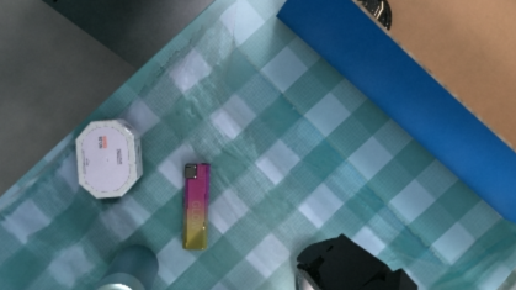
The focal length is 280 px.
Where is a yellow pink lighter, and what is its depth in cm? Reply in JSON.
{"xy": [191, 209], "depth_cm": 26.4}
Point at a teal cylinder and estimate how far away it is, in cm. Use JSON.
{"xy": [142, 258], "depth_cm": 24.9}
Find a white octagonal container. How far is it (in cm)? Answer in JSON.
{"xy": [101, 145], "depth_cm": 24.6}
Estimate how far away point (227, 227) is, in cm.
27.5
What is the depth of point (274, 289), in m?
0.28
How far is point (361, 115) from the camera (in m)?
0.28
